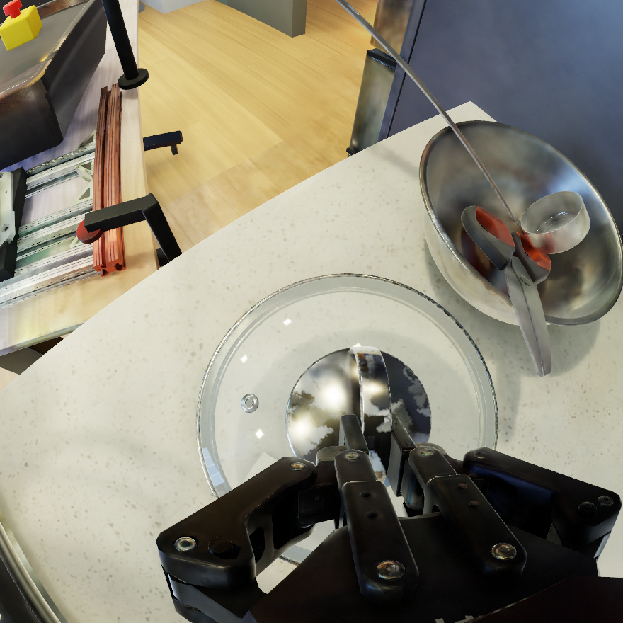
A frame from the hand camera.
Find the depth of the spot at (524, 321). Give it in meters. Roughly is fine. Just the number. 0.19
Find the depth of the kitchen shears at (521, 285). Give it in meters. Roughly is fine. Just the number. 0.22
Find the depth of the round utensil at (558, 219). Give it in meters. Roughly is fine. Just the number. 0.30
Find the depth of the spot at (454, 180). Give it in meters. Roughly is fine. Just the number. 0.32
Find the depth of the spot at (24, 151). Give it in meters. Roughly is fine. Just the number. 0.47
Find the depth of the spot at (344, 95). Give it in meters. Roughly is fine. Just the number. 1.72
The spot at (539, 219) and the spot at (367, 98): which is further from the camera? spot at (367, 98)
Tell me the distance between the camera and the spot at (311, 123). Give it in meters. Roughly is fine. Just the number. 1.62
